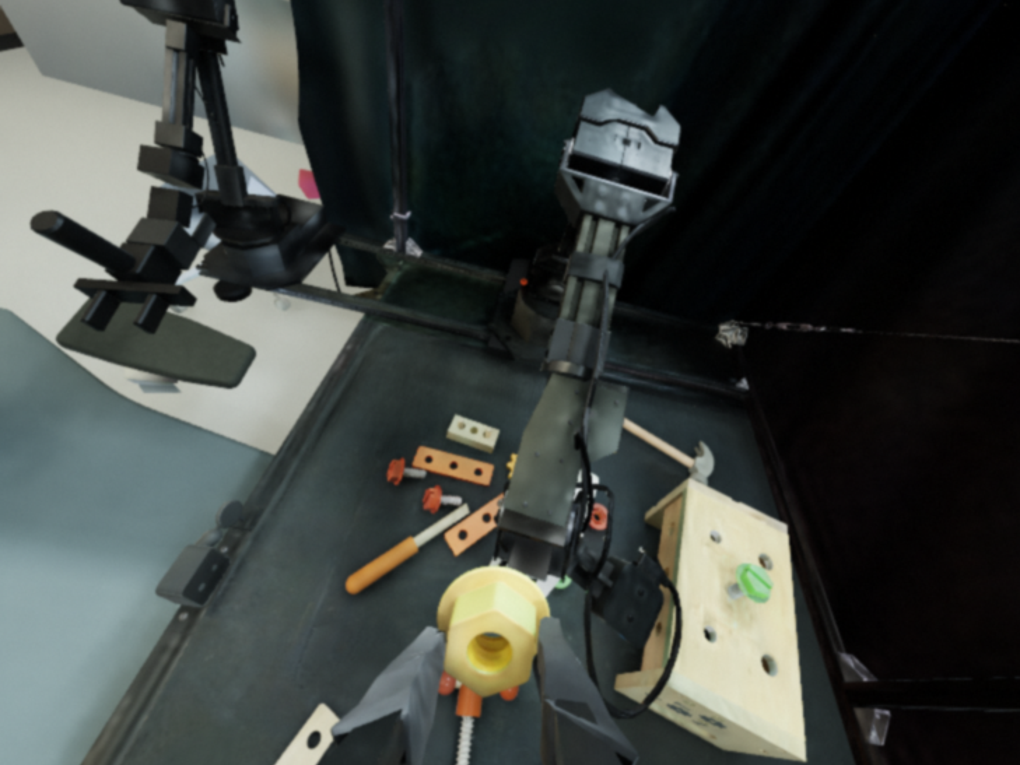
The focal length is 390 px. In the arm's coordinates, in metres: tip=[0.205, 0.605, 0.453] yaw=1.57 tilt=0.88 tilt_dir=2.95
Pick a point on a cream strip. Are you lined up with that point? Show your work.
Cream strip: pixel (291, 761)
Going straight down, the gripper lands at: (436, 678)
Offset right in the picture ≈ -0.116 m
Offset up in the picture ≈ -0.055 m
Picture right, in the arm's axes = (cos(yaw), sin(yaw)) = (cos(1.57), sin(1.57)) = (0.001, 1.000)
Picture up, in the arm's axes = (-sin(yaw), cos(yaw)) = (-1.000, 0.001)
Move = offset right × picture right + offset up × picture up = -0.116 × (0.001, 1.000) + (-0.055) × (-1.000, 0.001) = (0.055, -0.116) m
New position = tip + move = (0.205, 0.605) + (0.055, -0.116) = (0.260, 0.489) m
Distance to move = √(0.055² + (-0.116)²) = 0.128 m
Lined up (within 0.02 m)? 0.128 ≥ 0.02, so no
